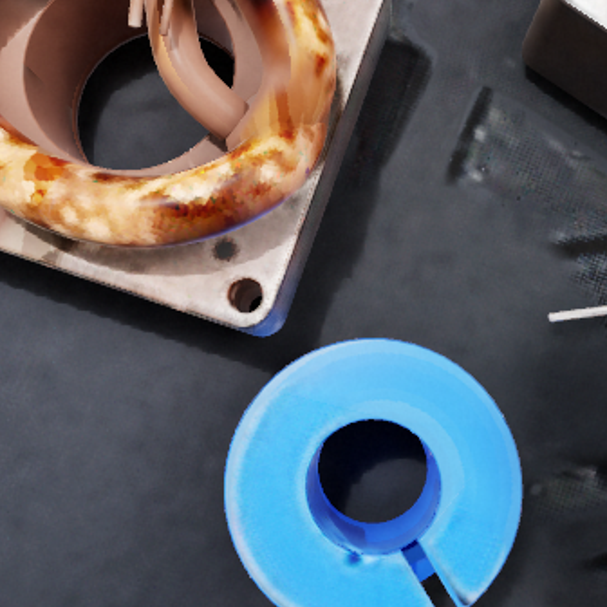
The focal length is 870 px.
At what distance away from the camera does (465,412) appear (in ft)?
0.483

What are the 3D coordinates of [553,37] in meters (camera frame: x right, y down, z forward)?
(0.048, -0.051, 0.162)

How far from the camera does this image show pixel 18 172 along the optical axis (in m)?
0.141

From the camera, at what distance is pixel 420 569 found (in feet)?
0.510

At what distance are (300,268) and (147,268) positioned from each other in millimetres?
33

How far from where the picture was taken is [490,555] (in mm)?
145

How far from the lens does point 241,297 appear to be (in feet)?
0.547

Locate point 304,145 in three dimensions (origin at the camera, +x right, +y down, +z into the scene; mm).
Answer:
(0, -26, 141)

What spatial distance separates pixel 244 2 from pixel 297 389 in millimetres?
65

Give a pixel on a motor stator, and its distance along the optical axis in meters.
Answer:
(2,161), 0.142 meters

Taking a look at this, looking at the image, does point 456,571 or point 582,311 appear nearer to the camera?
point 456,571

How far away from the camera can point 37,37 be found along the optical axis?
0.164m

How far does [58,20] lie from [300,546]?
0.106 m

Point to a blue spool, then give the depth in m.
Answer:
(468,551), 0.145 m

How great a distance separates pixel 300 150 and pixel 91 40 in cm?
6.6

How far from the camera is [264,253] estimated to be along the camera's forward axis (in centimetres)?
15.4

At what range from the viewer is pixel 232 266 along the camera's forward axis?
0.507 feet
